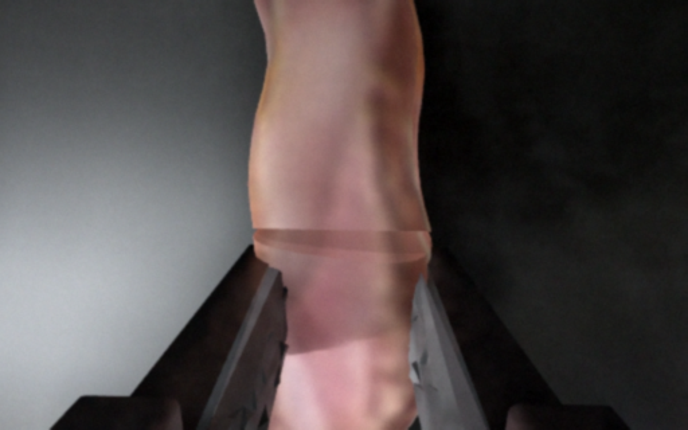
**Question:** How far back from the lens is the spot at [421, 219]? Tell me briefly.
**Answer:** Looks like 61 mm.

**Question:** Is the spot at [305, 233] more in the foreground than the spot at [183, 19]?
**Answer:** Yes.

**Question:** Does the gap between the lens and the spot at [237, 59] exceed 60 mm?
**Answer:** Yes.

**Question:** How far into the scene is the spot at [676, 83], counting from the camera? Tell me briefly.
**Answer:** About 91 mm from the camera.

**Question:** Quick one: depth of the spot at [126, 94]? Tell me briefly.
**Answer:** That's 97 mm.

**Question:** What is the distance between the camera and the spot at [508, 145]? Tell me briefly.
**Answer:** The camera is 95 mm from the spot at [508, 145].

